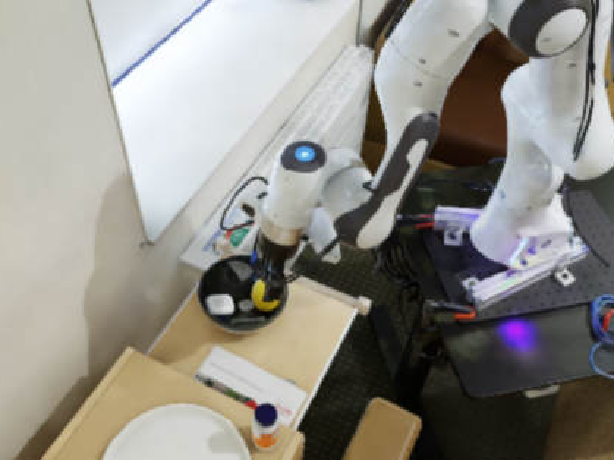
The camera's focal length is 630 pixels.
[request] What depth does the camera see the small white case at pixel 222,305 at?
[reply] Roughly 1.3 m.
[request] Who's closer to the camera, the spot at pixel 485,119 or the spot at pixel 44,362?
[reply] The spot at pixel 44,362.
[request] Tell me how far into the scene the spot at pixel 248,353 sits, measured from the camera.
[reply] Roughly 1.3 m.
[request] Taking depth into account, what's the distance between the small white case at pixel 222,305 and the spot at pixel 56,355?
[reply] Roughly 0.3 m.
